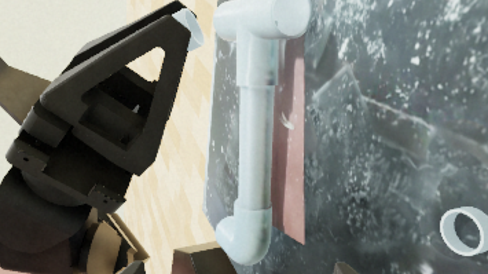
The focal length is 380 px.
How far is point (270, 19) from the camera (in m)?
0.246
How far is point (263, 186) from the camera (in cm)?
31.5
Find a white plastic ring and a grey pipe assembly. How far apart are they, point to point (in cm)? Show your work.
White plastic ring: pixel (452, 241), depth: about 17.3 cm
Grey pipe assembly: pixel (256, 117), depth: about 30.0 cm
Gap across the image: about 10.6 cm
Depth gap = 30.0 - 17.3 = 12.7 cm
Straight-line distance = sqrt(gap across the image^2 + depth gap^2) = sqrt(10.6^2 + 12.7^2) = 16.5 cm
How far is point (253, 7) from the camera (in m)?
0.264
